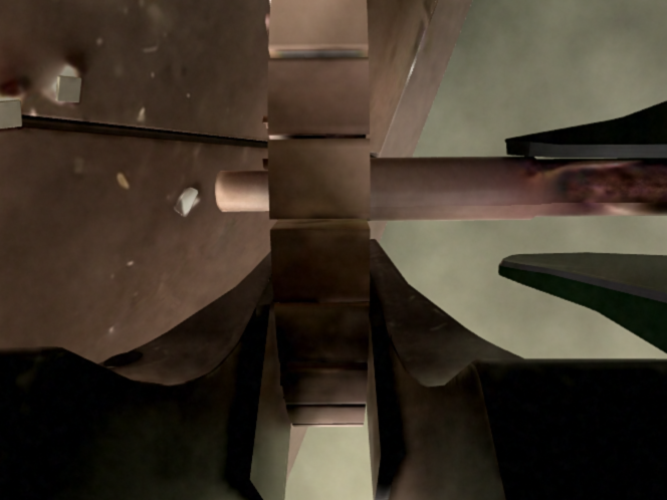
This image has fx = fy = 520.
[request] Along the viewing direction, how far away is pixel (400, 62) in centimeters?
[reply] 42.9 cm
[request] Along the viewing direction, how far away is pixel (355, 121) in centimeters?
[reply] 8.4 cm
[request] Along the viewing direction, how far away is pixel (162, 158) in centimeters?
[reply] 24.5 cm
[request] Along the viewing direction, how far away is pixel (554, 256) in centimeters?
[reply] 15.3 cm
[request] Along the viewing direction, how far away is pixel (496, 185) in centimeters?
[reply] 13.7 cm
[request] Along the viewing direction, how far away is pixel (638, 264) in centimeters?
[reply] 14.7 cm
